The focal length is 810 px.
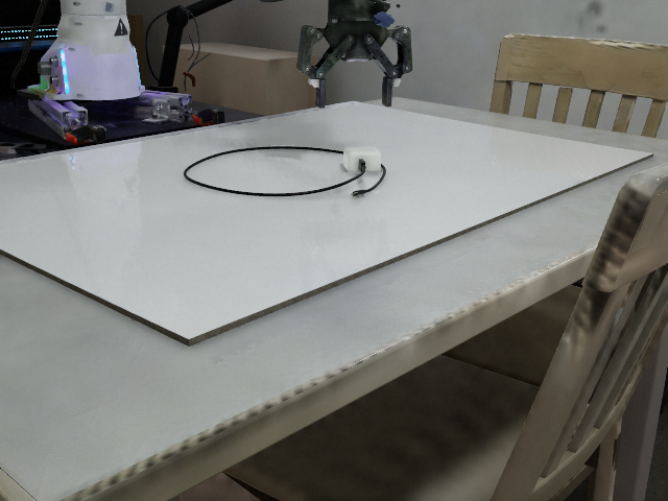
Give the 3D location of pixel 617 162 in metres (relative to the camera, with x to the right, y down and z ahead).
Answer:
(0.408, -0.127, 1.172)

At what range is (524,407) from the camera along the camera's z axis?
3.684ft

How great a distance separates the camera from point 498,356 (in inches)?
50.11

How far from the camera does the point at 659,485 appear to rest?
1.712m

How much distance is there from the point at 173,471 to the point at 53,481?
0.219ft

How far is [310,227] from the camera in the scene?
86.5 centimetres

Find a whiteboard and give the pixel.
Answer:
[123,200]

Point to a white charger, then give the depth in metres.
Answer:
[372, 157], 1.077 metres

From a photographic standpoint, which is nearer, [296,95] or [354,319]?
[354,319]

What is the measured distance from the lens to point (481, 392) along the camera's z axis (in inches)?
45.65

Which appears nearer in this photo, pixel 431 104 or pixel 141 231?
pixel 141 231

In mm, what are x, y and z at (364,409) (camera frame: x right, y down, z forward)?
(42, 218, 1112)

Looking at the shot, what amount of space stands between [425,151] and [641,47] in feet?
1.851

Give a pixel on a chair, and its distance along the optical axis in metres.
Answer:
(552, 64), 1.600 metres

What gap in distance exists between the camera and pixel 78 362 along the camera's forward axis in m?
0.580

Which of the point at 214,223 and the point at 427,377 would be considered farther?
the point at 427,377

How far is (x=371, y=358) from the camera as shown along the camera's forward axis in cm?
59.6

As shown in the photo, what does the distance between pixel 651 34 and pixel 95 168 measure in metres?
1.661

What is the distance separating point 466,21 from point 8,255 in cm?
204.6

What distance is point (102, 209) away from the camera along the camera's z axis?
90.8 cm
